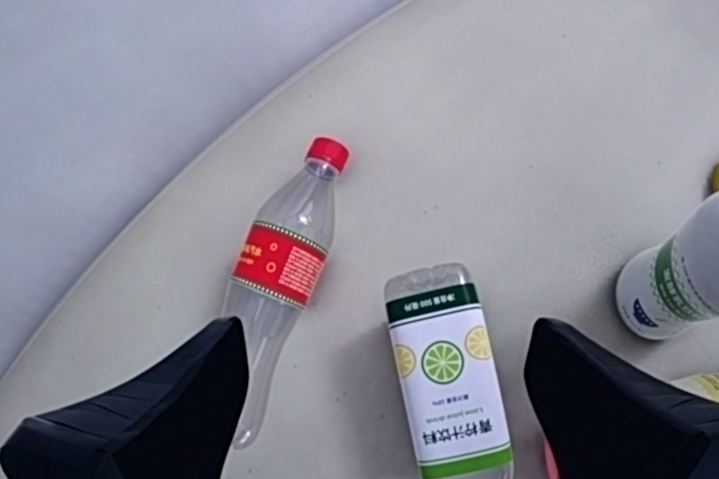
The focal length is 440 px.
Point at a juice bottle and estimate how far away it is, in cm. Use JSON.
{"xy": [456, 467], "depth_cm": 22.9}
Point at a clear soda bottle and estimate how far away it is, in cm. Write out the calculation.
Location: (274, 258)
Edge pixels: (228, 282), (303, 312)
Size in the image = √((303 − 228)² + (312 − 282)²) = 81 px
Physical size ≈ 5.5 cm
Depth = focal length × physical size ÷ size in the image = 440 × 5.5 ÷ 81 = 29.9 cm
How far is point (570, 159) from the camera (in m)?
0.318
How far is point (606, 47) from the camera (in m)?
0.337
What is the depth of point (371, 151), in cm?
34.8
